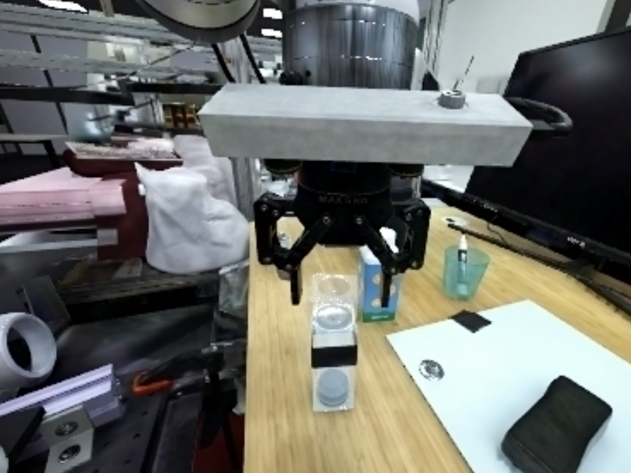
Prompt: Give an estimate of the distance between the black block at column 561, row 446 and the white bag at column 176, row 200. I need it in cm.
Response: Roughly 88.5 cm

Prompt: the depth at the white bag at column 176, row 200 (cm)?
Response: Roughly 79.8 cm

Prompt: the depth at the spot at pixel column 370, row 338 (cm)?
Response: Roughly 38.4 cm

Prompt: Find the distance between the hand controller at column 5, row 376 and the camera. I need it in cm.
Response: Roughly 34.8 cm

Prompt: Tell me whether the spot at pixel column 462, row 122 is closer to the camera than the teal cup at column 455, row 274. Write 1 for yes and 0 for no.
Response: 1

